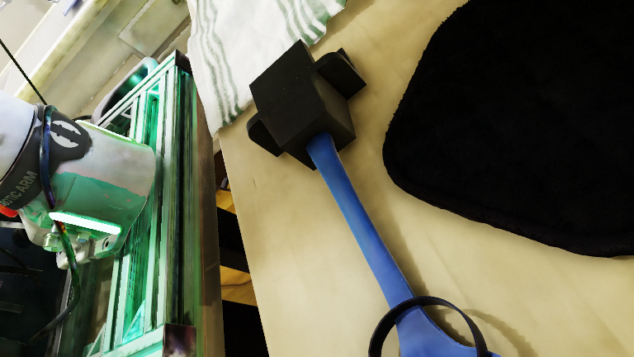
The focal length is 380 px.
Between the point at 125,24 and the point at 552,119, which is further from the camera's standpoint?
the point at 125,24

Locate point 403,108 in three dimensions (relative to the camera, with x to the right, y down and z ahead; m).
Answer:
(0.061, -0.049, 0.267)

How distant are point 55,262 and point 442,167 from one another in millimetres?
632

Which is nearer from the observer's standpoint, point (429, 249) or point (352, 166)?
point (429, 249)

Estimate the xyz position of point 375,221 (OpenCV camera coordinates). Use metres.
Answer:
(0.039, 0.029, 0.257)

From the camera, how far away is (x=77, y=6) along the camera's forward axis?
4.001 feet

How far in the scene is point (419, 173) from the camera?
0.238 meters

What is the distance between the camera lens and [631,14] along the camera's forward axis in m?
0.201

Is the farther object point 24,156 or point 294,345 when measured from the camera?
point 24,156

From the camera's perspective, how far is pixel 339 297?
0.824 feet

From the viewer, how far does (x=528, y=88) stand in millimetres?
220

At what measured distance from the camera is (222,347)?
42.7 cm

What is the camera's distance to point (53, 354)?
1.645 ft

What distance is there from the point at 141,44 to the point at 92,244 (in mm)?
930

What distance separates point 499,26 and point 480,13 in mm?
20

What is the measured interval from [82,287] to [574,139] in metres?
0.642

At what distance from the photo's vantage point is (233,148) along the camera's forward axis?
0.388 meters
